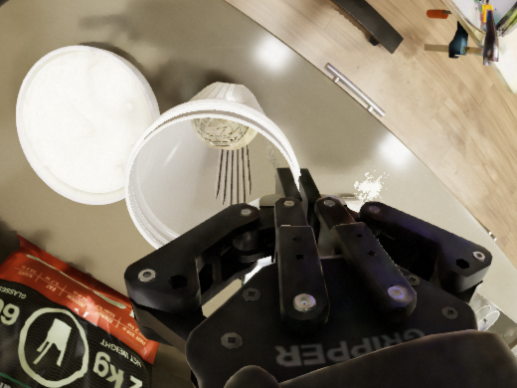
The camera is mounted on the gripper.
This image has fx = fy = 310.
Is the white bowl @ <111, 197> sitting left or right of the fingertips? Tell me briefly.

Left, no doubt.

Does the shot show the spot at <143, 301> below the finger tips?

Yes.

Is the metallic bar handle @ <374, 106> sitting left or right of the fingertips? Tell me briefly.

Right, no doubt.

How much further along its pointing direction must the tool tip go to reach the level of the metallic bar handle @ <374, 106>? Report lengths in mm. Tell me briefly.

Roughly 299 mm.

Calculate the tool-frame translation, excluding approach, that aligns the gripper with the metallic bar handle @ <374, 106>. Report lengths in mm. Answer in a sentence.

It's 187 mm right and 18 mm down.

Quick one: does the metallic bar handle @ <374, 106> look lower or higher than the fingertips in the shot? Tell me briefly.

In the shot, the metallic bar handle @ <374, 106> appears higher than the fingertips.

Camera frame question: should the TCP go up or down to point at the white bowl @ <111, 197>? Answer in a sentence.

Go down.

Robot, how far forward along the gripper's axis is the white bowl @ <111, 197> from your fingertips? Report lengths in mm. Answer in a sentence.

It's 117 mm.

